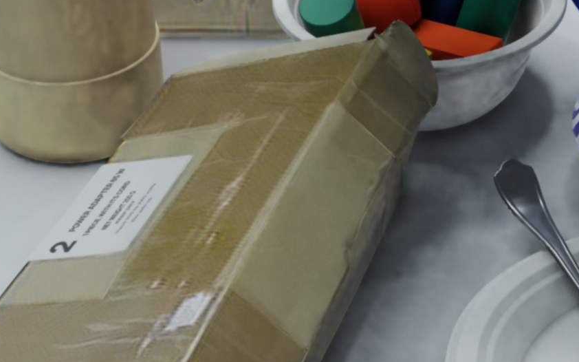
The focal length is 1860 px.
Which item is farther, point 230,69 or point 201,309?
point 230,69

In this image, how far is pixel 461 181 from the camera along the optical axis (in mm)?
946

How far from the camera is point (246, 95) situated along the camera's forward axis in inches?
34.89

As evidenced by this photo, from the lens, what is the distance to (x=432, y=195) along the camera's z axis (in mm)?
937

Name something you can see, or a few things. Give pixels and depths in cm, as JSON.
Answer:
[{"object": "long brown cardboard box", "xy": [157, 294], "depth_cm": 75.2}]

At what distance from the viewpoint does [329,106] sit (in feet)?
2.762

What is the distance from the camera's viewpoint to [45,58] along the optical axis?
935 millimetres

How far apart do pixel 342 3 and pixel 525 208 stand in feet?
0.517

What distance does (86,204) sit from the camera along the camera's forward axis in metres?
0.847

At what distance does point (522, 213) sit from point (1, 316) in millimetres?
253

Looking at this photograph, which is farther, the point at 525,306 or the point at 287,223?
the point at 525,306

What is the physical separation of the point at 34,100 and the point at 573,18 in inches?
12.86

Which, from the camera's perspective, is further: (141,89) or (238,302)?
(141,89)

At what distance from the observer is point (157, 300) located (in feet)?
2.454

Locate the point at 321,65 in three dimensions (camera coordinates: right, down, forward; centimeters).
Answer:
(1.5, -5.5, 88.3)

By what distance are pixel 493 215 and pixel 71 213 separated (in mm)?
214

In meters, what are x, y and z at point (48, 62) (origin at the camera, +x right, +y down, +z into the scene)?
(-0.121, -0.060, 0.936)

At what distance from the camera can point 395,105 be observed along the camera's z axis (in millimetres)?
868
